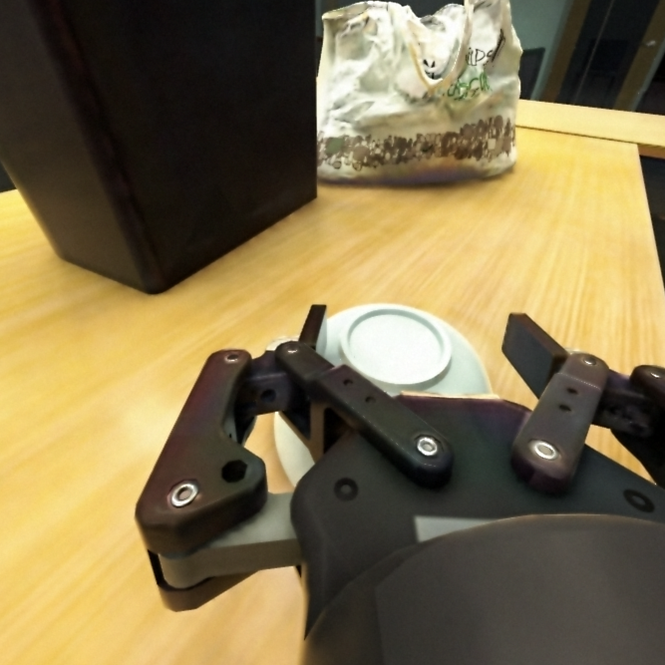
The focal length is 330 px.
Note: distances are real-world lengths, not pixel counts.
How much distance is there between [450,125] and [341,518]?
0.526 metres

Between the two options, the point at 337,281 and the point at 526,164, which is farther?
the point at 526,164

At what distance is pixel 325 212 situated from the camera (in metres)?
0.428

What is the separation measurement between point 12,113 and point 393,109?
1.297 ft

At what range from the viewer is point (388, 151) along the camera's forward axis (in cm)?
46.0

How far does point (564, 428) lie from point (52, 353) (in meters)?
0.301

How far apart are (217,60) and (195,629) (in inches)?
13.84

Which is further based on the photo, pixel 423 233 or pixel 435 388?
pixel 423 233

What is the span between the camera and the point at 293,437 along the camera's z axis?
17.2 centimetres

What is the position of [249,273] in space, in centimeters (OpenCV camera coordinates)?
(-7.7, -6.2, 32.3)

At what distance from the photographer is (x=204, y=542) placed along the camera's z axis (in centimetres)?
7.4

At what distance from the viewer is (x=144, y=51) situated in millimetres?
205

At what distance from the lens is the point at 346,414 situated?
8.8cm

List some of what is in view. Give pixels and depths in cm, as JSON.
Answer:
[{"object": "white cloth tote bag", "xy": [382, 89], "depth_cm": 42.7}]

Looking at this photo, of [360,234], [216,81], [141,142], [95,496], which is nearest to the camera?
[95,496]

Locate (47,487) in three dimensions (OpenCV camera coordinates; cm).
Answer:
(-13.8, 7.2, 18.7)

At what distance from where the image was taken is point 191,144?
0.860 feet

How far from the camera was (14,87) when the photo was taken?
0.209 m
